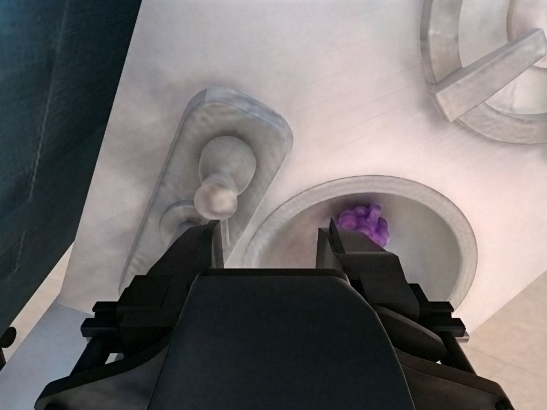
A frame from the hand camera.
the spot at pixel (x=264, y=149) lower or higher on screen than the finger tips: higher
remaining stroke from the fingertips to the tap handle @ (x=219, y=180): 1.4 cm
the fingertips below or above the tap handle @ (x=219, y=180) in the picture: below
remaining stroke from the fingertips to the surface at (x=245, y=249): 7.5 cm
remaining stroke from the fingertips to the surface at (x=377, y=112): 7.2 cm
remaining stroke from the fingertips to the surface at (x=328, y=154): 7.3 cm
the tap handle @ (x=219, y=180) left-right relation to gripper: left
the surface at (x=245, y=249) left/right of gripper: left
